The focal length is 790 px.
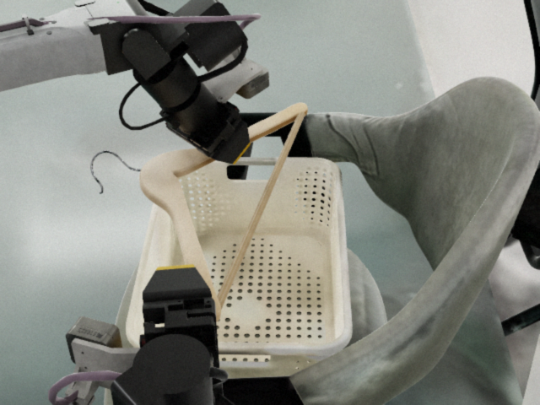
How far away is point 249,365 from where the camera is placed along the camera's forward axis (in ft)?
2.99

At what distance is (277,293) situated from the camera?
1.14m

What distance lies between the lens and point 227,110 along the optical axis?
0.95 meters

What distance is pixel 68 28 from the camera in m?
0.79

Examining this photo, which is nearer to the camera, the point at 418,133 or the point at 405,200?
the point at 418,133

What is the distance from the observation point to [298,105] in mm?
1103

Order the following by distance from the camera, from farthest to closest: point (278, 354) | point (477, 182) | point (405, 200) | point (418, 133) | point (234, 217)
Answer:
1. point (234, 217)
2. point (405, 200)
3. point (418, 133)
4. point (477, 182)
5. point (278, 354)

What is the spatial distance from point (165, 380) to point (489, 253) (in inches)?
15.30

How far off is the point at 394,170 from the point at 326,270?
182 mm

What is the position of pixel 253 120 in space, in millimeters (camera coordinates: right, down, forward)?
(-24, -120, 1152)

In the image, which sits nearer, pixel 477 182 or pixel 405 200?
pixel 477 182

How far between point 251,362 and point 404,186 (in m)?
0.36

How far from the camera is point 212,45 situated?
0.87 metres

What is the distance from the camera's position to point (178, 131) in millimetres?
965

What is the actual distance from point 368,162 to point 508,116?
0.978 ft

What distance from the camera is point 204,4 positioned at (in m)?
0.85

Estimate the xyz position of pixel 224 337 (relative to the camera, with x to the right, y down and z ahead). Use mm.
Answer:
(-62, 183, 1072)
